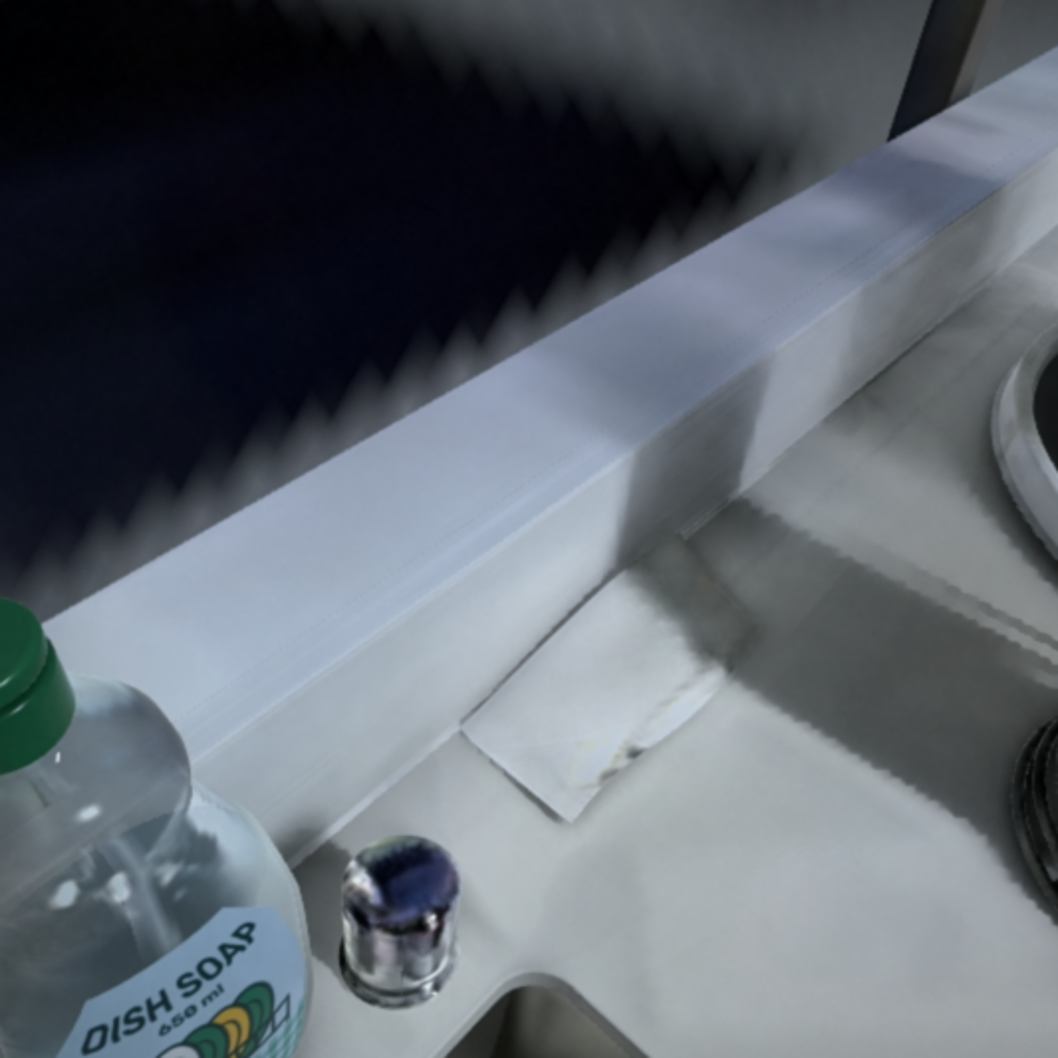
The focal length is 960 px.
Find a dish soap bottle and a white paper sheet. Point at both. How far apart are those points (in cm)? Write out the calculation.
Dish soap bottle: at (171, 979), depth ≈ 26.1 cm
White paper sheet: at (658, 608), depth ≈ 49.7 cm
Offset across the image ≈ 19.7 cm
Depth offset = 49.7 − 26.1 = 23.6 cm
Distance = √(offset across the image² + depth offset²) = √(19.7² + 23.6²) = 30.7 cm
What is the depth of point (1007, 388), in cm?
65.1
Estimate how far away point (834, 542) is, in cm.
56.2
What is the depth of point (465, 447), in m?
0.445
